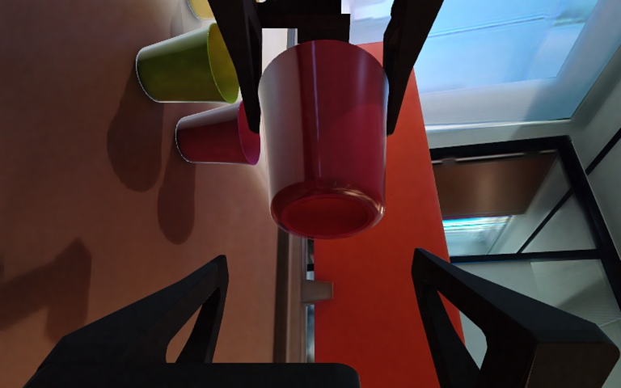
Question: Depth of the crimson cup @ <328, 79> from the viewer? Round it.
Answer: 16 cm.

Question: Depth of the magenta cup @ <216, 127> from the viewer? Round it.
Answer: 38 cm.

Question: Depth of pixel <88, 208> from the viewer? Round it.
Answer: 27 cm.

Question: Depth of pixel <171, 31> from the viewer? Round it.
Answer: 41 cm.

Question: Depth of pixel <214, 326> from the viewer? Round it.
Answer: 14 cm.

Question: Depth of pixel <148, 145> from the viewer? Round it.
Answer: 35 cm.

